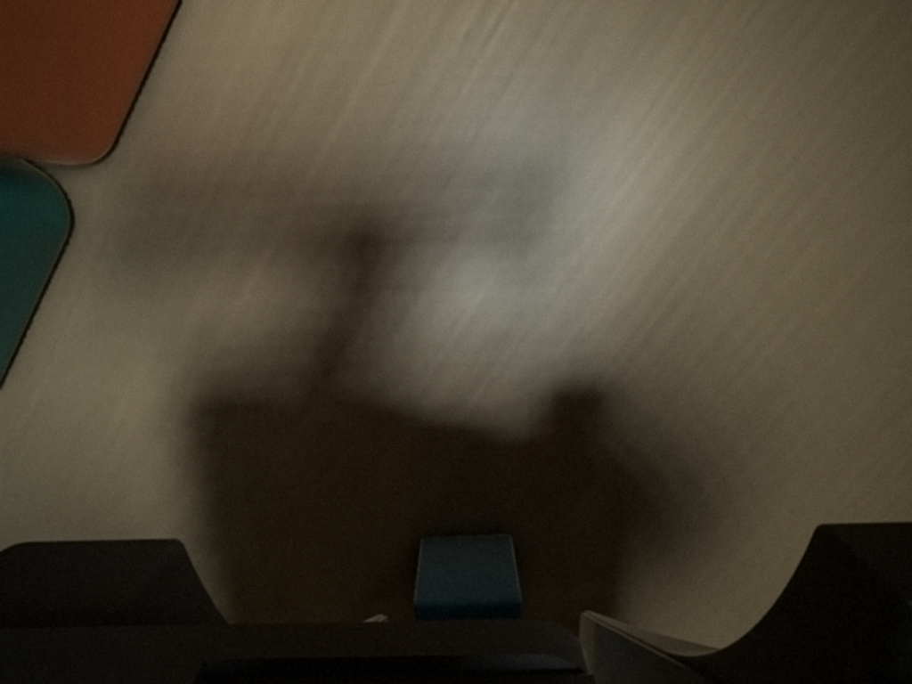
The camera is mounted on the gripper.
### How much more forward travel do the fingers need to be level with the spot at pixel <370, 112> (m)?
~0.034 m

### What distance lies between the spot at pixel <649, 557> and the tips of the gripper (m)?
~0.061 m

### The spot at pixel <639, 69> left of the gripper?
No

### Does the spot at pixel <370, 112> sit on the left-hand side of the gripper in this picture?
Yes

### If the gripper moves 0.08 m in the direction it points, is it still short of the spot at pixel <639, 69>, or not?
No

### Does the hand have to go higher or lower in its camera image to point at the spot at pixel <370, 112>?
Up

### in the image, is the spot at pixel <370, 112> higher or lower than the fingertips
Higher

